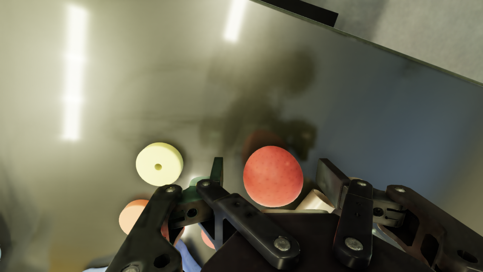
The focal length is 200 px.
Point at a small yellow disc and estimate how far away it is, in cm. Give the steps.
Location: (151, 166)
Edge pixels: (144, 148), (175, 180)
Apparent size = √((175 − 144)² + (180 − 148)²) = 45 px
Real size ≈ 3.7 cm
Depth = focal length × real size ÷ apparent size = 200 × 3.7 ÷ 45 = 16.4 cm
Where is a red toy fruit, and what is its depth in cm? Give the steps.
Location: (280, 170)
Edge pixels: (273, 145), (273, 206)
Apparent size = 206 − 145 = 61 px
Real size ≈ 4.4 cm
Depth = focal length × real size ÷ apparent size = 200 × 4.4 ÷ 61 = 14.4 cm
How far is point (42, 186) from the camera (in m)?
0.182
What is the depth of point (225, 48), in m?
0.154
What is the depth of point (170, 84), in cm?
16.0
